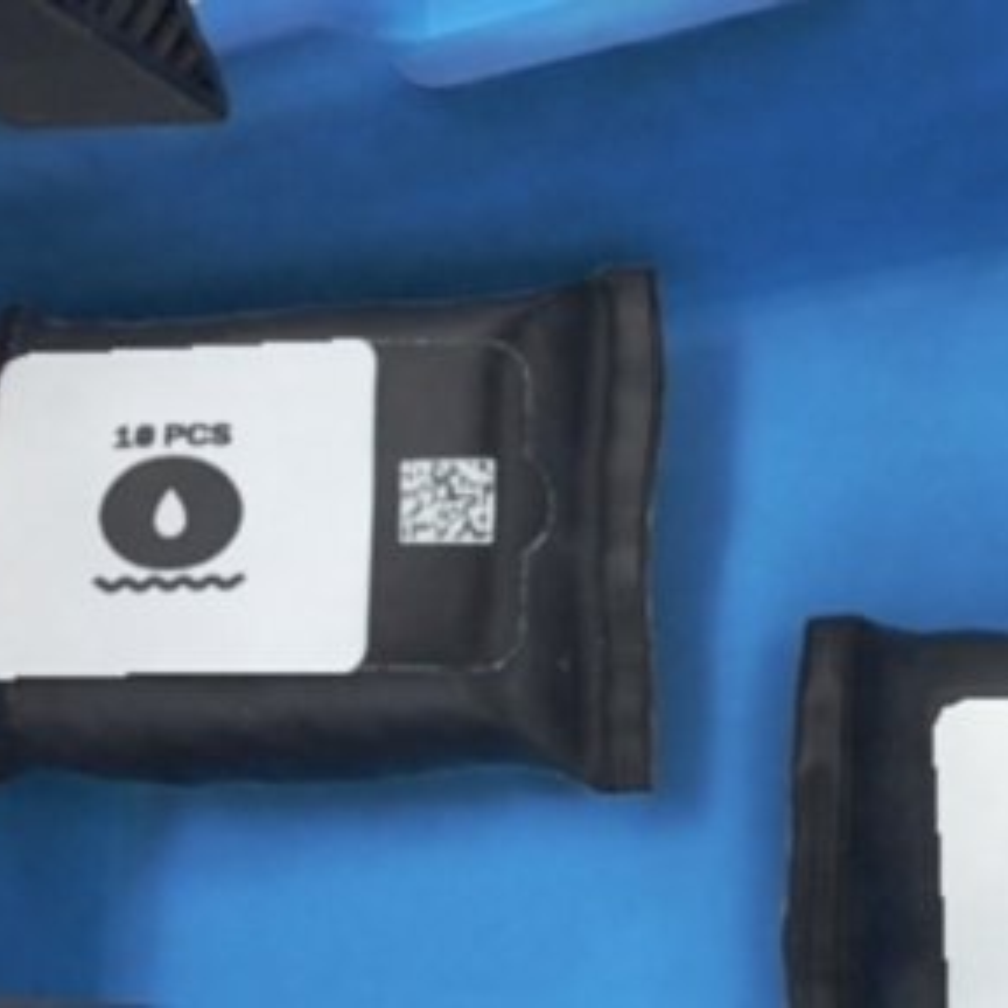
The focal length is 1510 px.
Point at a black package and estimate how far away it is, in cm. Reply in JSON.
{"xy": [348, 498], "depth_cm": 23.8}
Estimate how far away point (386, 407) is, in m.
0.240
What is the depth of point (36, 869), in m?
0.263
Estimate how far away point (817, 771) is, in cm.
22.6
